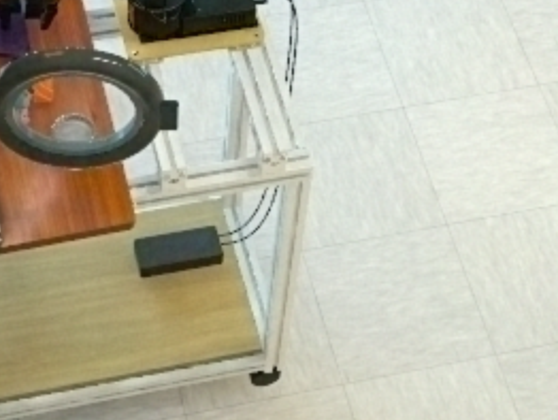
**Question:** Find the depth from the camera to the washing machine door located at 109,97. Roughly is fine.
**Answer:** Depth: 7 feet.

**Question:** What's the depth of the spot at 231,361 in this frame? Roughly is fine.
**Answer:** Approximately 10 feet.

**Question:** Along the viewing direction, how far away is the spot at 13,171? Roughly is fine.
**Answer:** 8 feet, roughly.

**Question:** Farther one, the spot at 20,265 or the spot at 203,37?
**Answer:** Farther: the spot at 20,265

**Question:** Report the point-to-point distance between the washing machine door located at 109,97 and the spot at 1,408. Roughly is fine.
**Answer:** roughly 3 feet

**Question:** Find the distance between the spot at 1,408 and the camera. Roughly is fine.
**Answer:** 10 feet, roughly.

